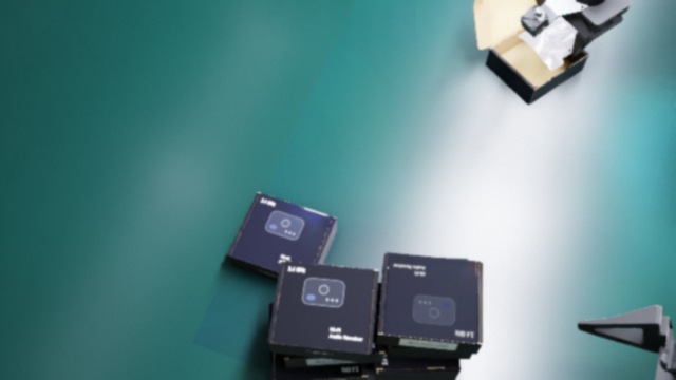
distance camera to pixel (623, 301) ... 0.853 meters
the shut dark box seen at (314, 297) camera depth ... 0.743 meters
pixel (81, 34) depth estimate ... 1.063 meters
